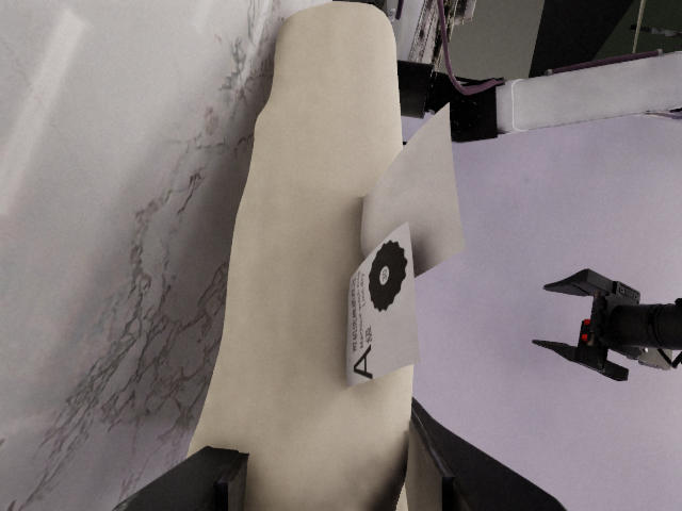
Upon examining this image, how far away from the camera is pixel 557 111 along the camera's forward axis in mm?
421

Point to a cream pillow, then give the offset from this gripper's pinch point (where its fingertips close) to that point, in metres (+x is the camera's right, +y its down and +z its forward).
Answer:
[334, 249], offset (-0.003, -0.075, -0.015)

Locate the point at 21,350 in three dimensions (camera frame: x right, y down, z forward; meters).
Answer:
(-0.104, 0.031, 0.126)

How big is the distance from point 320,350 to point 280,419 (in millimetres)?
24

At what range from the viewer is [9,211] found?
112 millimetres

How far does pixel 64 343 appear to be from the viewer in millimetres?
141

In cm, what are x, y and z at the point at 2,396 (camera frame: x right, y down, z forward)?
(-10.8, 4.5, 12.3)

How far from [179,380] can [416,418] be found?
15.2 centimetres

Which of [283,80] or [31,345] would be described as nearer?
[31,345]

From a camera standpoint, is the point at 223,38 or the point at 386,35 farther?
the point at 386,35

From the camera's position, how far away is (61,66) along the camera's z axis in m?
0.116

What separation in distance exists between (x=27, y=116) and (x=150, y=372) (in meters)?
0.131

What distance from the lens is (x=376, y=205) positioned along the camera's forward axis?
0.139 m

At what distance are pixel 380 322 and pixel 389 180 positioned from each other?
0.052 meters

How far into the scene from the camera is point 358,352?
4.72 inches

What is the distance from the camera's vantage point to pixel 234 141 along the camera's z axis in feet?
0.726

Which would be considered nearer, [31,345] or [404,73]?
[31,345]

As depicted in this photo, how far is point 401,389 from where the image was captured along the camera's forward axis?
0.130 metres
